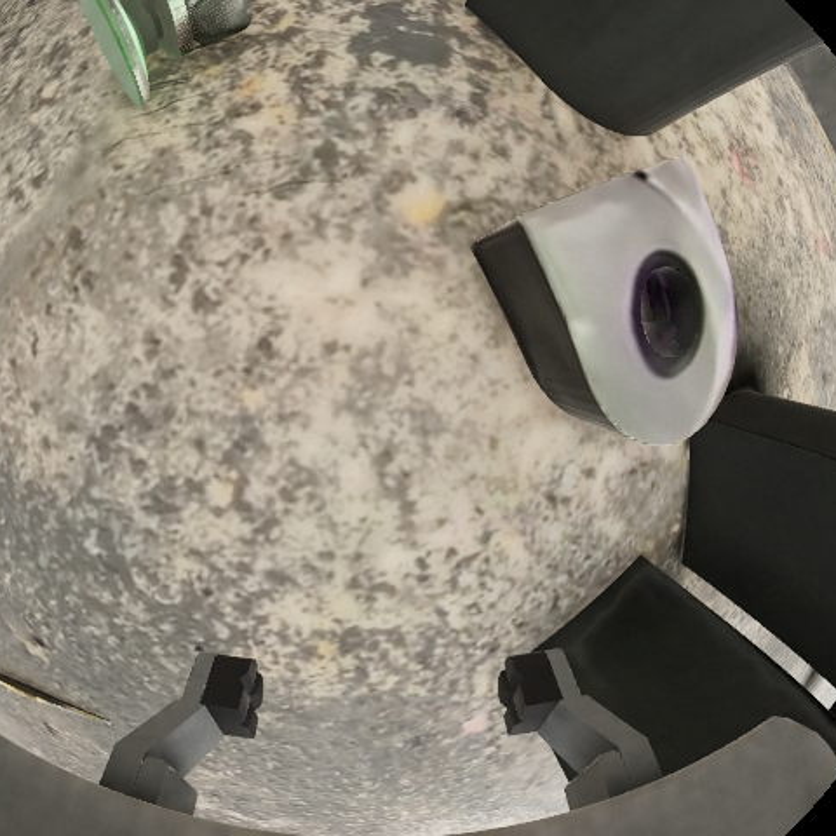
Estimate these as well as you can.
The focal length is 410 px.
### How far away along the pointing direction is the short block at pixel (648, 354) from the gripper fingertips? Report lengths in centimeters. Use a full sentence.
The forward offset of the short block at pixel (648, 354) from the gripper's fingertips along the gripper's axis is 10.2 centimeters.

### Please report the up or down distance, in the wrist camera image, between the gripper's pointing line and the short block at pixel (648, 354). Report lengths in centimeters. Use a full sentence.
In the end effector frame, the vertical misalignment between the approach axis and the short block at pixel (648, 354) is 6.4 centimeters up.

### Left or right: where is the short block at pixel (648, 354) relative to the jaws? Use a full sentence.
From the hand's current position, the short block at pixel (648, 354) is to the right.

### is the gripper right of the point at (502, 32)
no

### The point at (647, 96) — left of the gripper or not?
no

### How much farther forward along the tool axis is the point at (647, 96) than the fingertips? Report lengths in centimeters. Use a full sentence.
The gripper's remaining advance to be level with the point at (647, 96) is 13.9 centimeters.

### How does the arm need to move the fingertips, in the gripper frame, to reach the point at (669, 82)? Report lengths in centimeters. Use a full sentence.
In gripper coordinates, the offset from the fingertips to the point at (669, 82) is 15.8 centimeters right, 21.9 centimeters up and 11.9 centimeters forward.

